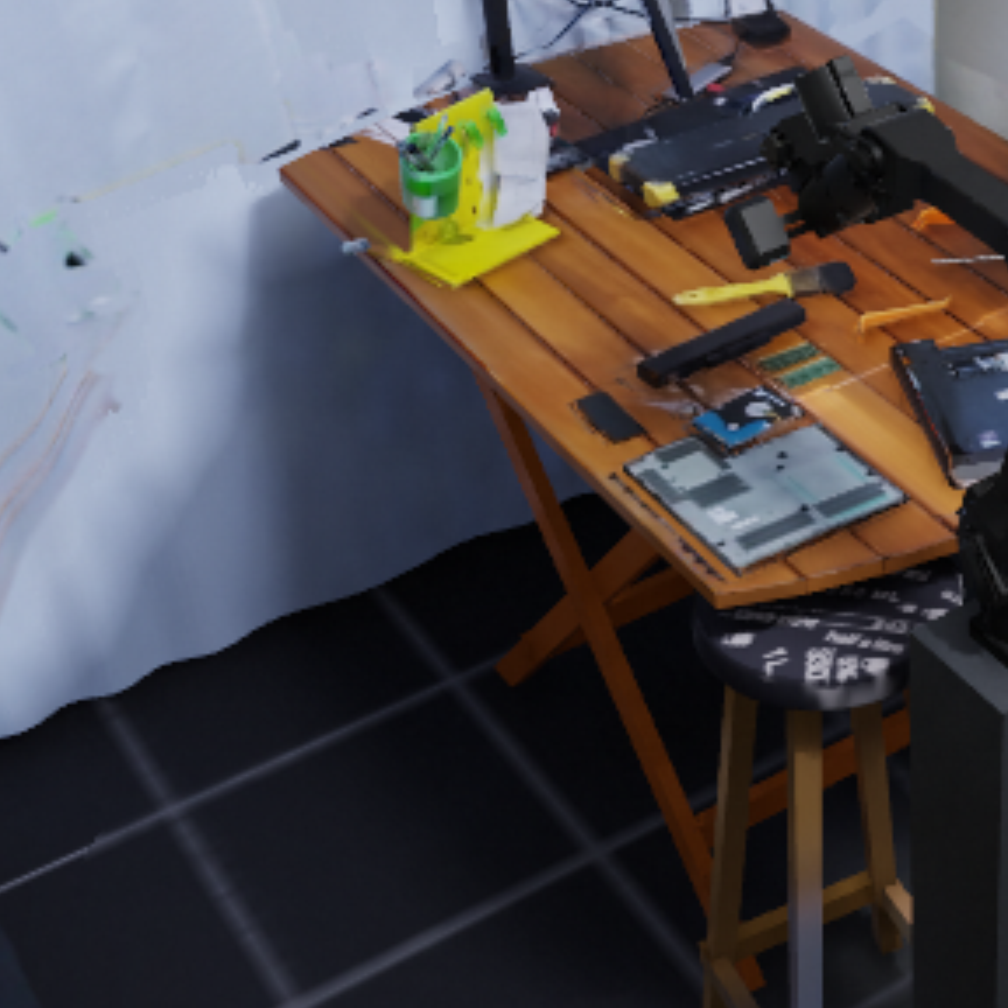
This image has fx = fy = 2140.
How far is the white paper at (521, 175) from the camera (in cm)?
259.3
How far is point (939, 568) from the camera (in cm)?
217.4
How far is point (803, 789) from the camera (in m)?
2.171
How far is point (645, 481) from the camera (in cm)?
217.6
